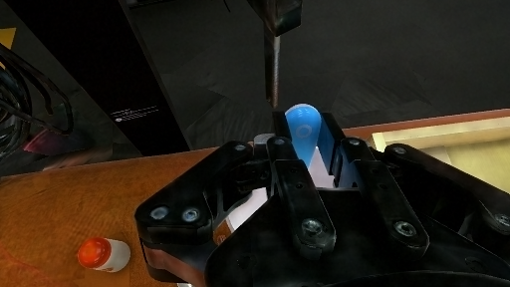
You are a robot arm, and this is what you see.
**how much do we shift the wrist sideways to center the fingers on the black cable seen at (25, 109)
Answer in a sentence.**
Measured sideways from the fingers, the position of the black cable seen at (25, 109) is 22.0cm to the left.

**How far does the hand have to reach forward to get level with the black cable seen at (25, 109)? Answer in a sentence.**
In the pointing direction, the distance still to close between the jaws and the black cable seen at (25, 109) is 5.9cm.

